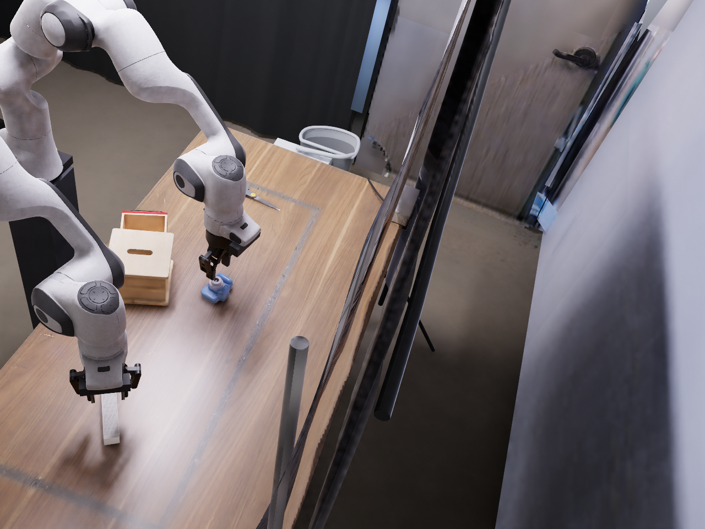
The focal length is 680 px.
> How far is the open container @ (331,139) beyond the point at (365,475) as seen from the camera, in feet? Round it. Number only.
3
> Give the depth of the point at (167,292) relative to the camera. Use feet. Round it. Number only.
6
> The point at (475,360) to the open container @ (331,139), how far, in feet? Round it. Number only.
4
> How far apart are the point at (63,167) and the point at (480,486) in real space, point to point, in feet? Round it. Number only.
6
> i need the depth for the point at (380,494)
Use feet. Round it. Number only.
8
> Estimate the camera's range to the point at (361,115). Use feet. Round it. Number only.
11
